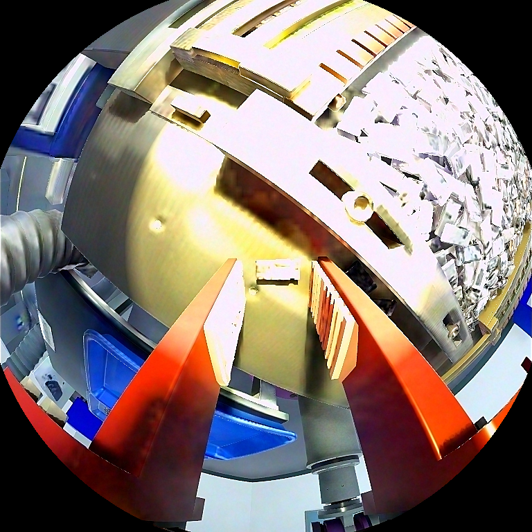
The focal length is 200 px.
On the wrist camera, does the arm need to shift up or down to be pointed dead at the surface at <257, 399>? Down.
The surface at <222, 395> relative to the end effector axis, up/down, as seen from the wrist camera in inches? Down 7.8 inches.
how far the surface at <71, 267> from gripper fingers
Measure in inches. 11.2 inches.
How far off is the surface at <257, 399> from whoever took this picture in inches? 10.1 inches.
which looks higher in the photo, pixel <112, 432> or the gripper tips The gripper tips.
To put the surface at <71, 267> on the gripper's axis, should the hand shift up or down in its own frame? Down.
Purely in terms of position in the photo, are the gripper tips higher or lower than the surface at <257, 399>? Higher.
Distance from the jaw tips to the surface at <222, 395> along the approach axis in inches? 2.7 inches.
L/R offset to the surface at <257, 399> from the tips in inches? Left 0.8 inches.
